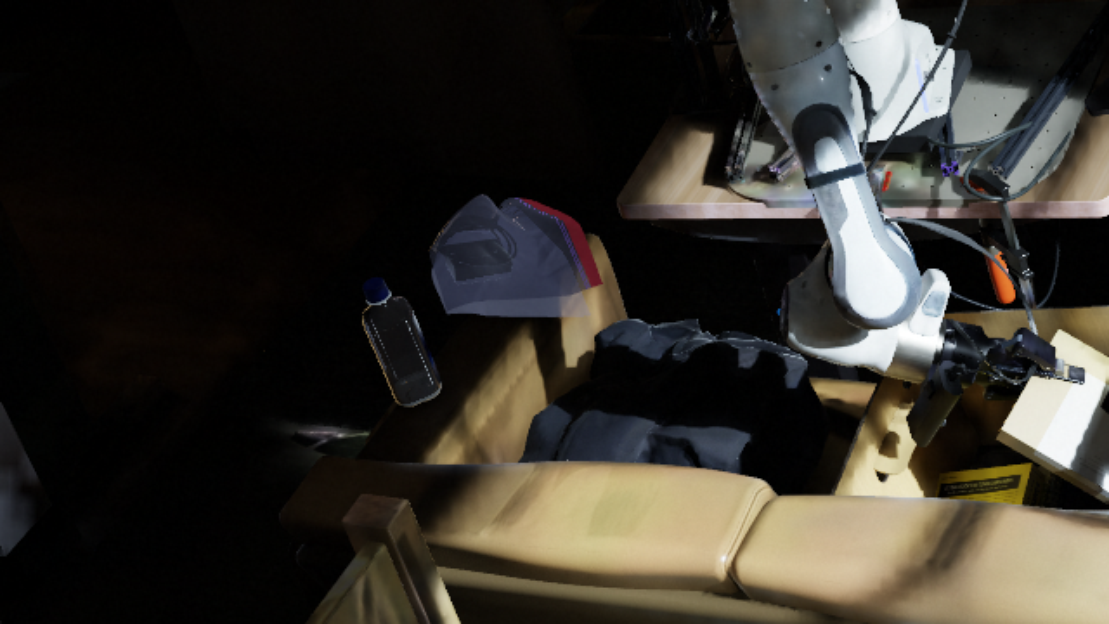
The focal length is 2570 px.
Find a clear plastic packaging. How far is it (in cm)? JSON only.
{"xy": [479, 252], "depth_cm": 337.7}
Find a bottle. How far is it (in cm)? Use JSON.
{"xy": [413, 368], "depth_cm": 326.2}
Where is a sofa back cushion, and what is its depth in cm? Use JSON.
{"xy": [512, 507], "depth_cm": 281.7}
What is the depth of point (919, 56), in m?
3.316
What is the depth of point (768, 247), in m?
3.473
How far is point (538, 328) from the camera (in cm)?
340.8
